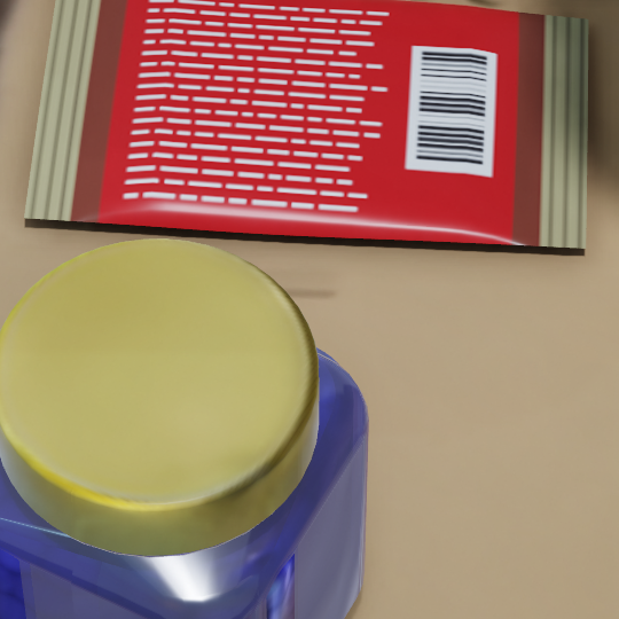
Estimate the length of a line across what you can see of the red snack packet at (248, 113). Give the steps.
Actual size ≈ 11.6 cm
Endpoints: (40, 104), (588, 128)
Apparent size = √((588 - 40)² + (128 - 104)²) = 549 px
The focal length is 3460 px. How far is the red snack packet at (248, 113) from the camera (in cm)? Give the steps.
Depth = focal length × actual size / apparent size = 3460 × 11.6 / 549 = 73.1 cm
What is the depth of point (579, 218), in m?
0.718
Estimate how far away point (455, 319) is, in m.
0.710
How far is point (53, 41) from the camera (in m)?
0.743
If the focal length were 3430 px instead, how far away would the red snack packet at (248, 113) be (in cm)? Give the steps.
Depth = focal length × actual size / apparent size = 3430 × 11.6 / 549 = 72.5 cm
